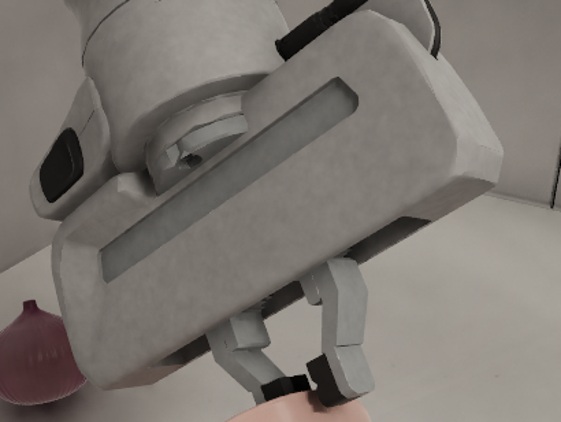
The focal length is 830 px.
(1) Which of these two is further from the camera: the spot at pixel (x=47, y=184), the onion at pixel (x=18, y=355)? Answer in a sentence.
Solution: Seen from the camera, of the spot at pixel (x=47, y=184) and the onion at pixel (x=18, y=355) the further one is the onion at pixel (x=18, y=355).
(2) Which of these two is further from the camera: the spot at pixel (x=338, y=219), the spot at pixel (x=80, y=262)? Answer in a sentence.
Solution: Seen from the camera, of the spot at pixel (x=338, y=219) and the spot at pixel (x=80, y=262) the further one is the spot at pixel (x=80, y=262).
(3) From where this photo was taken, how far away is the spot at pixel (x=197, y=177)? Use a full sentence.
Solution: The distance between the camera and the spot at pixel (x=197, y=177) comes out to 32.9 cm.
